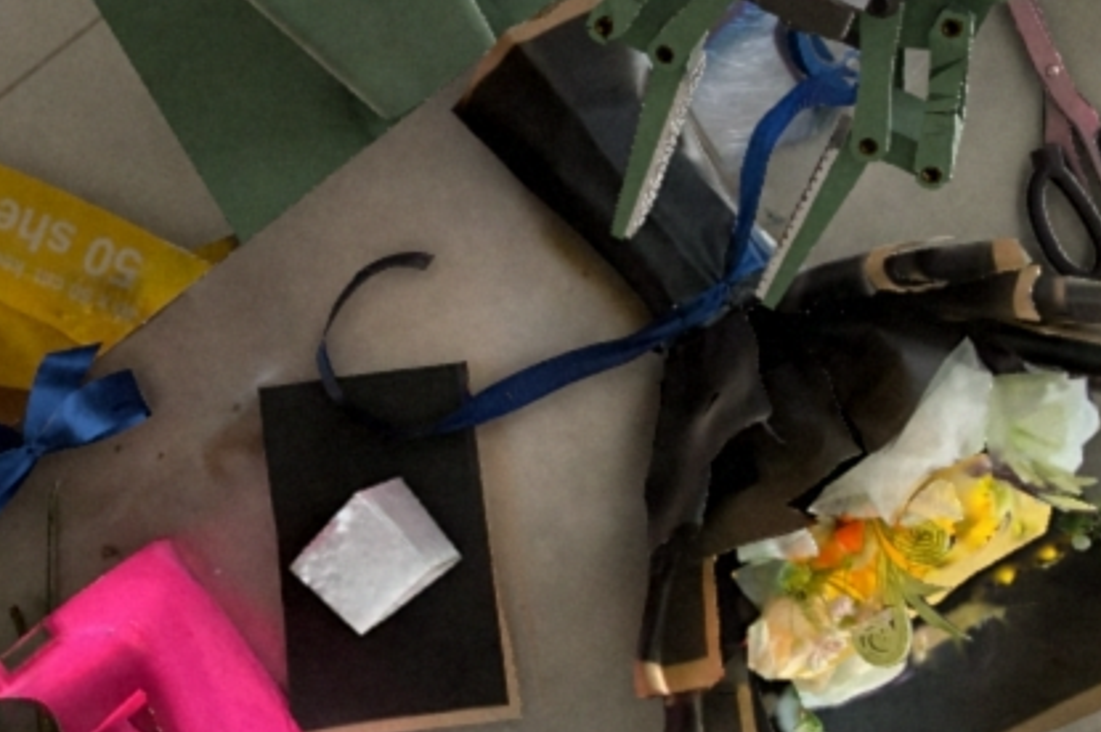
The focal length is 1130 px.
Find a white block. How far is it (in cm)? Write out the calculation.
Pixel: (359, 552)
Edge pixels: (319, 596), (426, 512)
Span in the image = √((426 − 319)² + (596 − 512)²) = 136 px
Actual span ≈ 6.8 cm
Distance = focal length × actual span ÷ span in the image = 1130 × 6.8 ÷ 136 = 56.5 cm
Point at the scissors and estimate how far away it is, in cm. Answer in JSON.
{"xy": [1067, 104], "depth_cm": 57.4}
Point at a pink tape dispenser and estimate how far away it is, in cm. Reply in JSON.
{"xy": [160, 706], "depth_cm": 51.8}
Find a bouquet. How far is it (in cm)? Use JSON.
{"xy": [900, 637], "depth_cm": 47.5}
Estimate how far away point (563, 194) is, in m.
0.541
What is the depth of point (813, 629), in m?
0.489
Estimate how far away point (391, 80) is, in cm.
108.5
